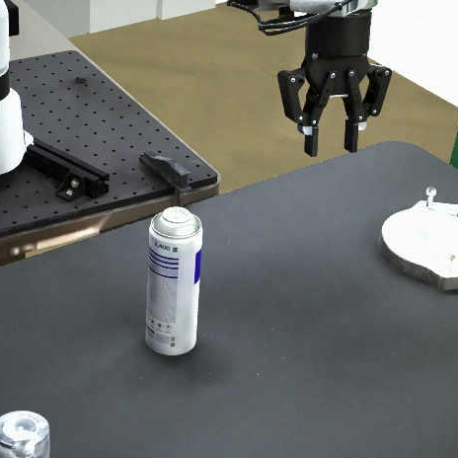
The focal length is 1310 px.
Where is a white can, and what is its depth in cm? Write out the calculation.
Position in the image: (171, 337)
Opposite edges: (148, 280), (199, 282)
Apparent size = sqrt((199 - 148)**2 + (282 - 280)**2) = 51 px
Actual size ~ 5.9 cm
Distance from the camera = focal length * actual size / apparent size = 1310 * 5.9 / 51 = 151.5 cm
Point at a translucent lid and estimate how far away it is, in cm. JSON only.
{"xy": [21, 440], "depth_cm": 133.1}
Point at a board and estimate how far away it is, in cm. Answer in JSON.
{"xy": [452, 247], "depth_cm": 174.3}
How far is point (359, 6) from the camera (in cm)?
144.6
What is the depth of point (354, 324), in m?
1.62
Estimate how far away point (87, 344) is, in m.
1.55
